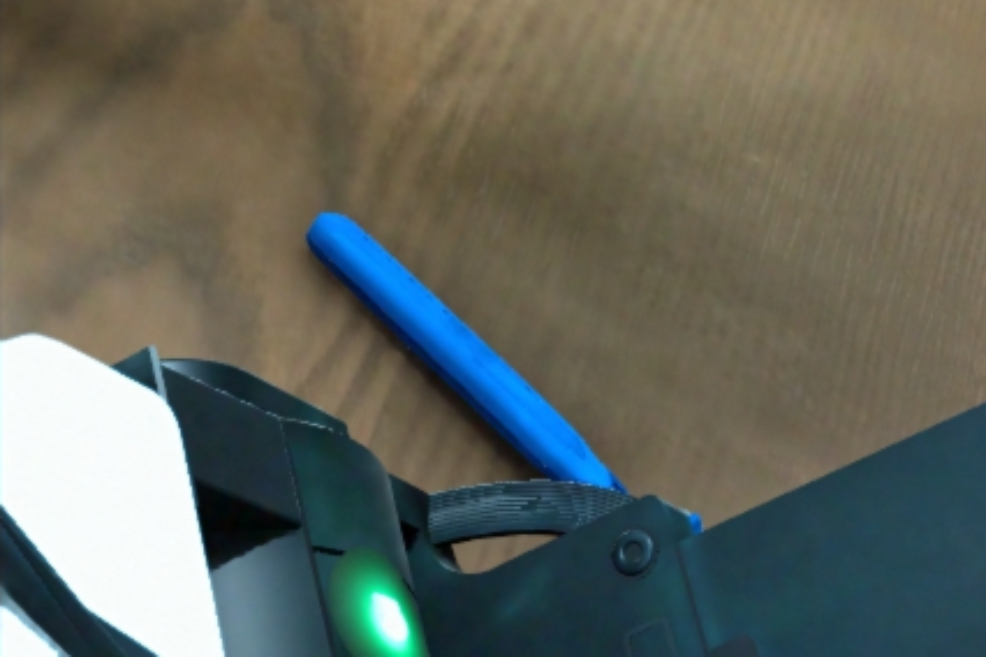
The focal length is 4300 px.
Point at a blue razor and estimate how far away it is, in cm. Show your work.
Location: (415, 301)
Opposite edges: (446, 382), (485, 342)
Span in pixels = sqrt((485 - 446)^2 + (382 - 342)^2) = 56 px
Actual span ≈ 1.3 cm
Distance = focal length * actual span / span in pixels = 4300 * 1.3 / 56 = 99.8 cm
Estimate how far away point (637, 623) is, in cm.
49.1
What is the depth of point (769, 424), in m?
1.05
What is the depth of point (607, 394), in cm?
102.8
